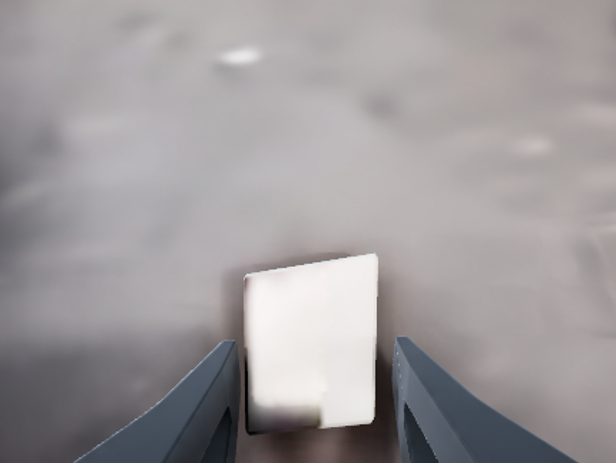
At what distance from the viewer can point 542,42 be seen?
157 millimetres

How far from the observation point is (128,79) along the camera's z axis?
6.08 inches

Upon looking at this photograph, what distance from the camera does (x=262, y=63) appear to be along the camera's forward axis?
0.156 m

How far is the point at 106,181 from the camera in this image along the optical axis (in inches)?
5.59

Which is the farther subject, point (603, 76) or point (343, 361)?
point (603, 76)

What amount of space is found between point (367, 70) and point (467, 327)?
0.082 metres

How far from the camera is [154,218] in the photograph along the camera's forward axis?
0.138 m

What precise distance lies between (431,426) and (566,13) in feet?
0.473

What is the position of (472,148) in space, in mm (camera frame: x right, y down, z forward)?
(48, -24, 143)

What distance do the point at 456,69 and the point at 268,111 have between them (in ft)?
0.195

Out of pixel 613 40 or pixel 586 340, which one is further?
pixel 613 40

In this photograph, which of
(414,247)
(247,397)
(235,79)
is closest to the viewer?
(247,397)

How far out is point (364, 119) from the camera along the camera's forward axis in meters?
0.148

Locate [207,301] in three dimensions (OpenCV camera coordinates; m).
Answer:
(-0.026, 0.018, 0.129)

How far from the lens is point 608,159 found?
0.141 meters

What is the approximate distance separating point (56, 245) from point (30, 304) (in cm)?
1.6

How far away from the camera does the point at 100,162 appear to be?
0.144 metres

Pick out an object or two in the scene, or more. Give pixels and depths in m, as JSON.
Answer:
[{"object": "white block", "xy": [290, 386], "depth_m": 0.110}]
